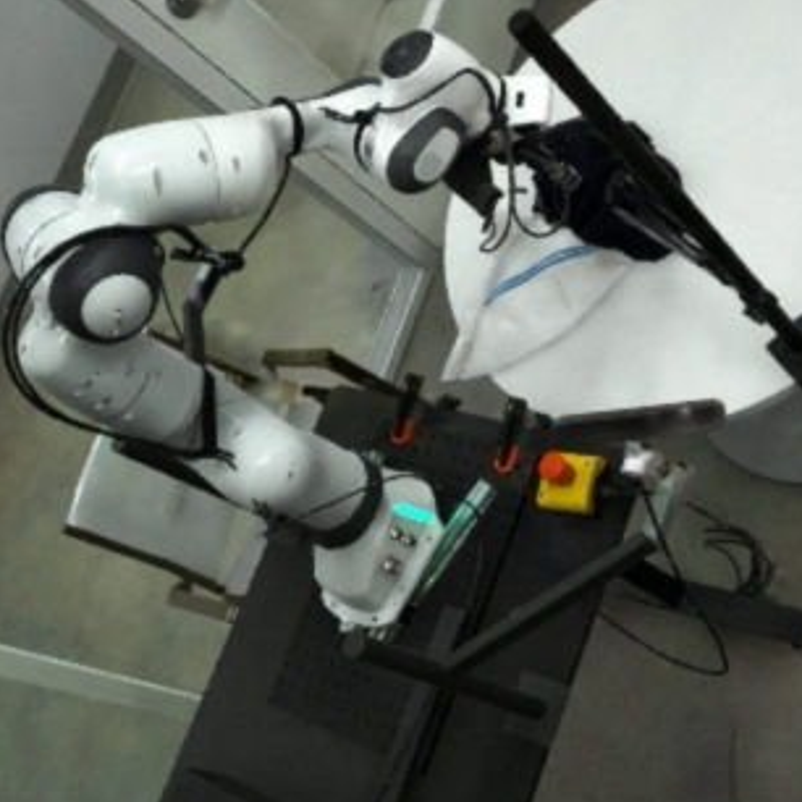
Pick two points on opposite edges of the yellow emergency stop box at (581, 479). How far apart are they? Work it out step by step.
Actual span ≈ 7.9 cm
Edges: (578, 516), (584, 456)
Span in the image = √((584 - 578)² + (516 - 456)²) = 60 px
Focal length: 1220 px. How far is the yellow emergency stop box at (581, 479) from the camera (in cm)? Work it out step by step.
Distance = focal length · actual span / span in the image = 1220 · 7.9 / 60 = 160.6 cm
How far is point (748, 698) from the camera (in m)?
2.310
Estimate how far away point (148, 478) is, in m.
2.430
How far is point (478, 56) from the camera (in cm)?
323.9
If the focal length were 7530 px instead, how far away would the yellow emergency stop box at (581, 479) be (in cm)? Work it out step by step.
Distance = focal length · actual span / span in the image = 7530 · 7.9 / 60 = 991.5 cm
